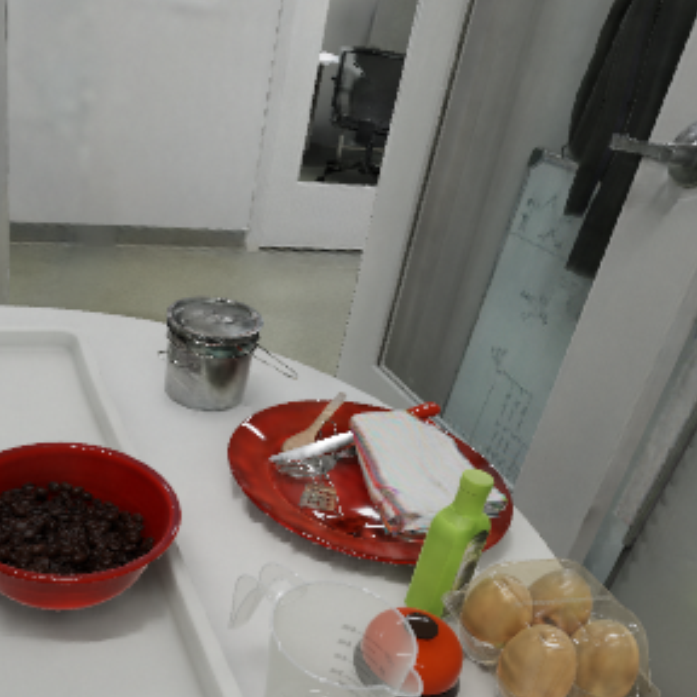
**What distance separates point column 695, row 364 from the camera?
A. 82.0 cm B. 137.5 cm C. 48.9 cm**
B.

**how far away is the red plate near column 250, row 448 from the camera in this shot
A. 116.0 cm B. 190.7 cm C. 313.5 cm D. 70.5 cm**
D.

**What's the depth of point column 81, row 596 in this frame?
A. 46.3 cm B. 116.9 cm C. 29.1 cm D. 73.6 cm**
A.

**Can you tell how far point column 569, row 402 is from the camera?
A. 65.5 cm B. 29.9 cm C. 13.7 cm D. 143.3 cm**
D.

